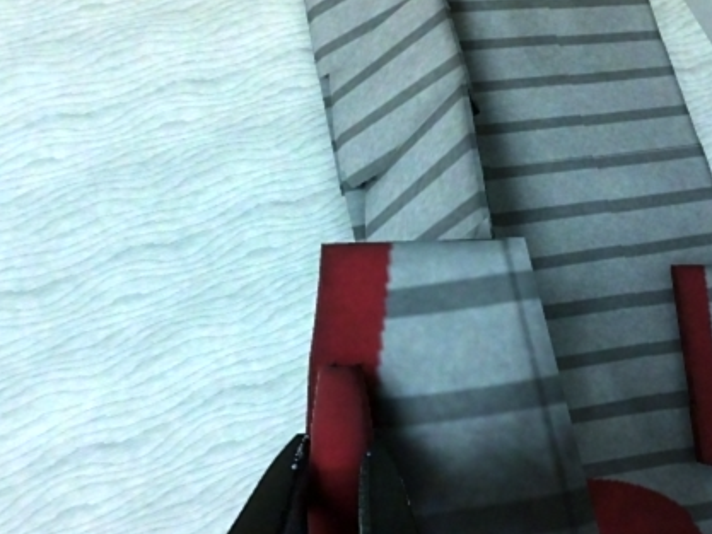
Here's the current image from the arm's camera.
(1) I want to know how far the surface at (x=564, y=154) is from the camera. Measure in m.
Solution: 0.257 m
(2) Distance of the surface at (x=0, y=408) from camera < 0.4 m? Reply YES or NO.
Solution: YES
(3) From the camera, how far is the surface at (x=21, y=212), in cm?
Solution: 22.7 cm
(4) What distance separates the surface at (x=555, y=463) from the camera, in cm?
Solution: 10.4 cm
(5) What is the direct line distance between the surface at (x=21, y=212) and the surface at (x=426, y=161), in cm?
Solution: 19.2 cm
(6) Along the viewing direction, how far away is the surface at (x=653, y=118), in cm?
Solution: 26.8 cm
